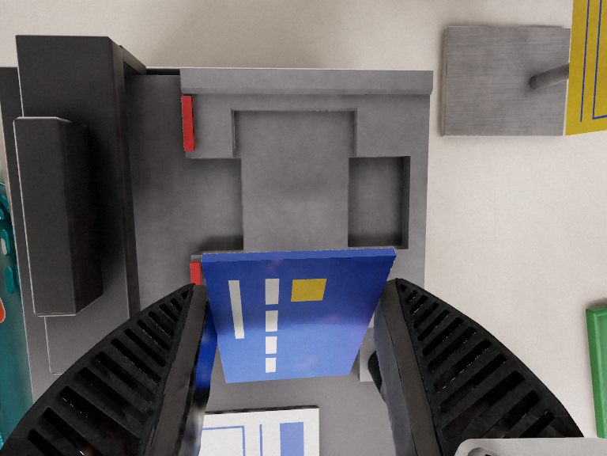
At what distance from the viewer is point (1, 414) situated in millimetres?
284

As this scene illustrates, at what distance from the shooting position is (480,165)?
1.156 ft

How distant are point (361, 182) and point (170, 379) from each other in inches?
5.27

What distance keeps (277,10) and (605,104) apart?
0.246 metres

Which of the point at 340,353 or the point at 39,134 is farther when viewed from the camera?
the point at 340,353

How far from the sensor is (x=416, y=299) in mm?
123

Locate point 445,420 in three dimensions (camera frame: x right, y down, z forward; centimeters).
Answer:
(3.3, 4.5, 9.0)

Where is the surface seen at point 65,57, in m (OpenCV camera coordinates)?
(-0.091, -0.065, 0.149)

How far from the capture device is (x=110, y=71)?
152 millimetres

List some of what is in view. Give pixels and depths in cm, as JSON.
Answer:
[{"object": "metal stand", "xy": [522, 81], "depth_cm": 33.7}, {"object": "card", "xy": [308, 296], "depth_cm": 12.2}]

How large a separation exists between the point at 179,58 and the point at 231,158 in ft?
0.580

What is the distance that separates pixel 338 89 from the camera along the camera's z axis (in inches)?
7.10

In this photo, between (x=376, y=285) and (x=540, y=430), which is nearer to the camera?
(x=540, y=430)

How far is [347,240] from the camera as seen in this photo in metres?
0.196

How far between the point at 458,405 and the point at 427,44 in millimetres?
320

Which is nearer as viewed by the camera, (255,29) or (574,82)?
(574,82)

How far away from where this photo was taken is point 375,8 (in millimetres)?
327

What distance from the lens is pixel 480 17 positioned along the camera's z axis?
335mm
